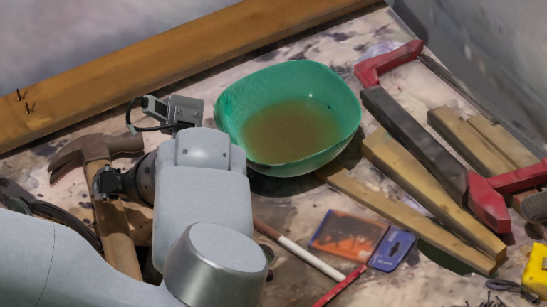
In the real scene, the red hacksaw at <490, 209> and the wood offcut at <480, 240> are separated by 4 centimeters, point to point.
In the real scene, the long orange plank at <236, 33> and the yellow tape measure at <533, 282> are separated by 56 centimeters, point to point.
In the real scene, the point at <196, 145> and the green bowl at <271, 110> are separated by 42 centimeters, point to point.
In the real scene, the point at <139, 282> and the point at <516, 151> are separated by 78 centimeters, point to point.
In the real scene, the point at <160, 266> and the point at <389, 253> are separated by 48 centimeters, point to point.
